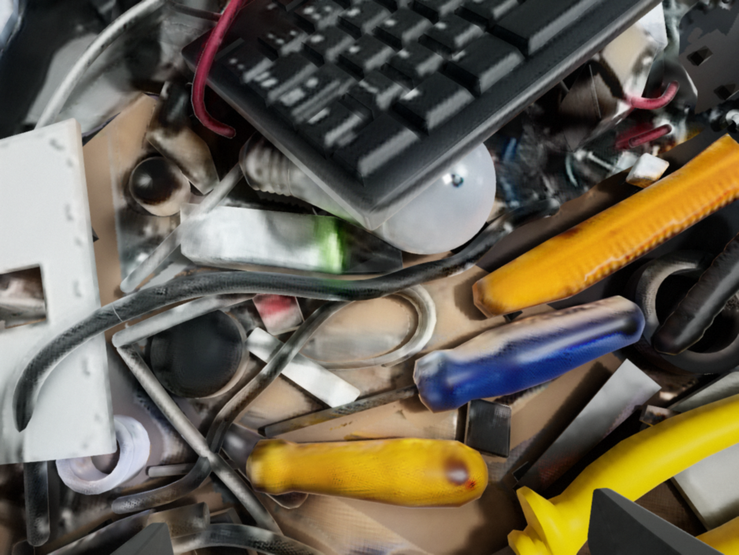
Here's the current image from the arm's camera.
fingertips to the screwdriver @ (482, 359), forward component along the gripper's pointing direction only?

Approx. 0.096m

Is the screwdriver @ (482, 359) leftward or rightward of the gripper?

Right

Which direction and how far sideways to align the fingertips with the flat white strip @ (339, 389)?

Left: 0.012m

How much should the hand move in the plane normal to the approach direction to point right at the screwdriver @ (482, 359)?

Right: 0.042m / down: 0.014m

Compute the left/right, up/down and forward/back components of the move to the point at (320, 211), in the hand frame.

Left: 0.021m / up: 0.033m / forward: 0.146m

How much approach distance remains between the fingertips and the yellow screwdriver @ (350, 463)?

Approx. 0.080m

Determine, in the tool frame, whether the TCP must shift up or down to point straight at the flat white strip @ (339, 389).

Down

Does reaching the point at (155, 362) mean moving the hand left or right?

Left

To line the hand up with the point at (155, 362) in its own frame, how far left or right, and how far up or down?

Left: 0.086m / down: 0.020m

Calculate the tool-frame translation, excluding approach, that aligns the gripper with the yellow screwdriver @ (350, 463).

Left: 0.008m / down: 0.048m

